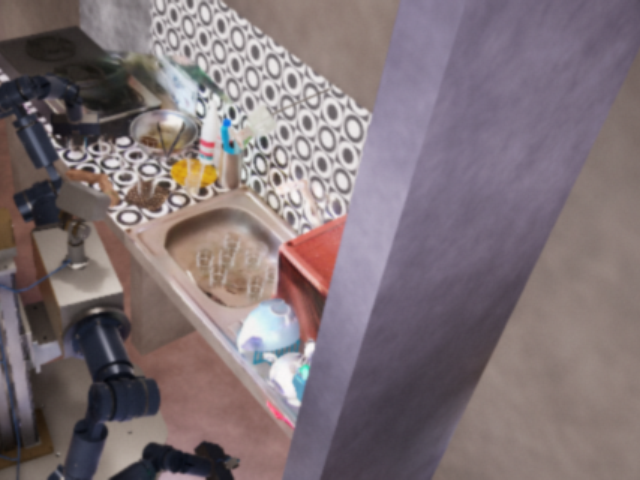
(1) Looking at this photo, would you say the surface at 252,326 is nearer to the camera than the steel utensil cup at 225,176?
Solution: Yes
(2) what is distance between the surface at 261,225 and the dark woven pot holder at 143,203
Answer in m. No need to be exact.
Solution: roughly 0.4 m
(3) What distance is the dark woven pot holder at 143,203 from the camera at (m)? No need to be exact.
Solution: Looks like 2.7 m.
